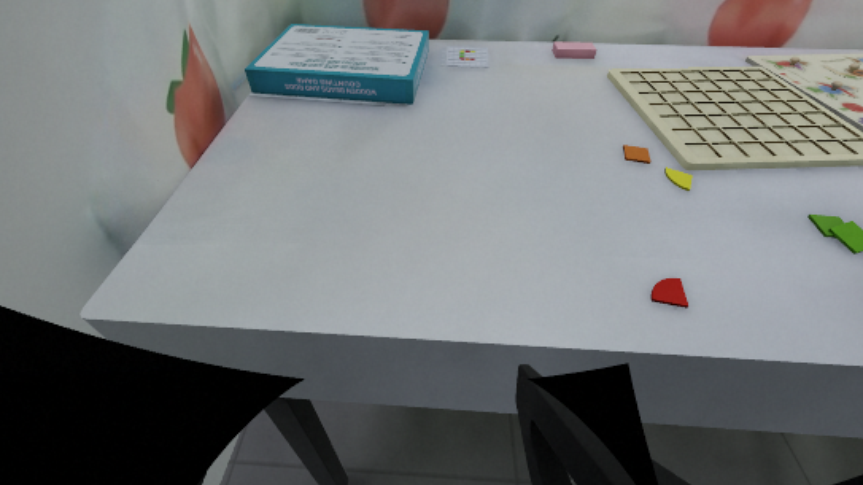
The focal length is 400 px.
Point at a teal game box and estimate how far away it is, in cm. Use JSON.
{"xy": [297, 72], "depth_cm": 50.2}
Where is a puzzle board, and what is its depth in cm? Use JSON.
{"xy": [855, 116], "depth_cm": 46.9}
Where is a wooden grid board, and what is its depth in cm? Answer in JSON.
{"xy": [771, 108], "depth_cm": 47.9}
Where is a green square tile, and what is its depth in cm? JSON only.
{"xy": [847, 234], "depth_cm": 33.6}
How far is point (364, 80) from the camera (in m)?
0.49
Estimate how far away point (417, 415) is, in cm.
91.4
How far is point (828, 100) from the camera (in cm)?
49.7
